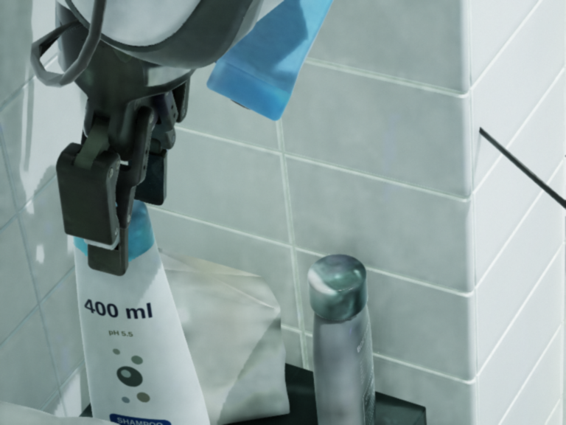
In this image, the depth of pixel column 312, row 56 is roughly 103 cm.
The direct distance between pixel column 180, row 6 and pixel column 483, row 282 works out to 45 cm.
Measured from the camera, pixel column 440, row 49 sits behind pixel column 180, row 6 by 28 cm.
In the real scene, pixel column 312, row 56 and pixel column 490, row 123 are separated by 11 cm, point to point.
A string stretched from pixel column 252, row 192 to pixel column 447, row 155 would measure 15 cm.
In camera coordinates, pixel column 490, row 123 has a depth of 104 cm.
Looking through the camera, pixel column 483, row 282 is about 110 cm away.
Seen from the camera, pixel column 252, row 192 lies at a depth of 112 cm.
